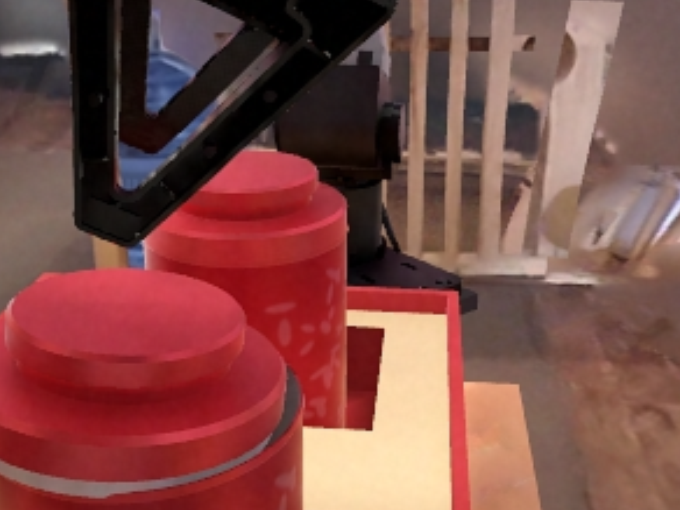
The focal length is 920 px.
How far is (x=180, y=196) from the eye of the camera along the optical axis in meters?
0.200

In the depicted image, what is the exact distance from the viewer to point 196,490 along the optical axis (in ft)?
0.792

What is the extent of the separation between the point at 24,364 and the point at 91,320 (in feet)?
0.070

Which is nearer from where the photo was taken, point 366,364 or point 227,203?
point 227,203

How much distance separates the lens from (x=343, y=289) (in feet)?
1.407

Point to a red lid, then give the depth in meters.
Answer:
(82, 376), 0.238 meters

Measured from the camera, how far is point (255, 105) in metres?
0.198

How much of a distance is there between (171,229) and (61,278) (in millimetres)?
108

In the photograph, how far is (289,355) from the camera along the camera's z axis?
16.05 inches

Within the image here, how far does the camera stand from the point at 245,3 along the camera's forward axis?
7.39 inches

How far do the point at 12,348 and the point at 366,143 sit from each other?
389 mm

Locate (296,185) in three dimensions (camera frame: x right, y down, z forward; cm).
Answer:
(-1.9, -3.1, 39.9)

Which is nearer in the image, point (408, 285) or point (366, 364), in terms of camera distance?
point (366, 364)

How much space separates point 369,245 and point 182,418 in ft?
1.431

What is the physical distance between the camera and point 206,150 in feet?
0.644

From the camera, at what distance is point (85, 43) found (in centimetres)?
18.9

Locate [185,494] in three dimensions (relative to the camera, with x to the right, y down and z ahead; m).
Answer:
(-0.040, 0.062, 0.241)
